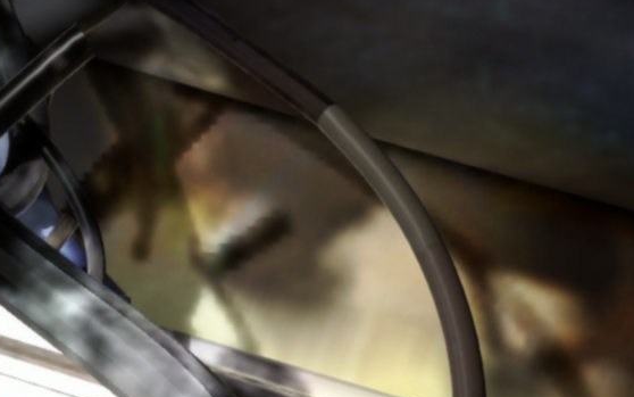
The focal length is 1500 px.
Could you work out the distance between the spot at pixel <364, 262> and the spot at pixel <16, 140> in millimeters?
101
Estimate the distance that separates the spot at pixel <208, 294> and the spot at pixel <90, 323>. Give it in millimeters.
101
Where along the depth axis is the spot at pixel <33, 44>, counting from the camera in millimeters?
357
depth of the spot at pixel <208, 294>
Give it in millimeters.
392
